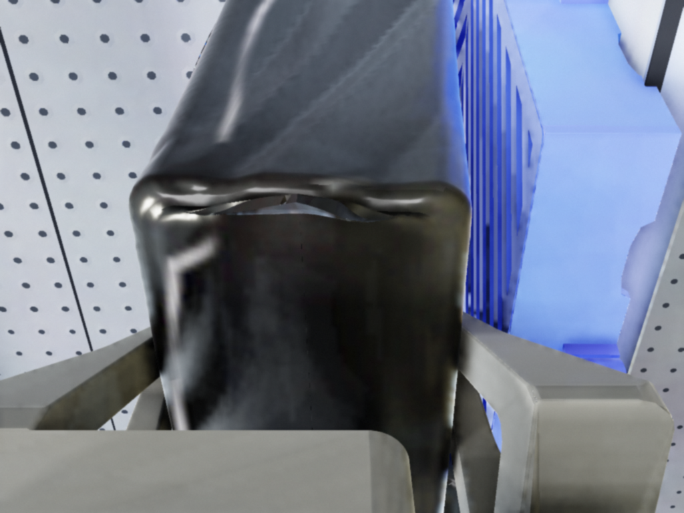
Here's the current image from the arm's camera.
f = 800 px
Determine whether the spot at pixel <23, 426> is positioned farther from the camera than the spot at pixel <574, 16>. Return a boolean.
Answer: False
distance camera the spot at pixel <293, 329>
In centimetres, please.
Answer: Roughly 14.6 cm
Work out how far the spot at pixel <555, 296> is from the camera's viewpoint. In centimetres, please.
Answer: Roughly 20.9 cm
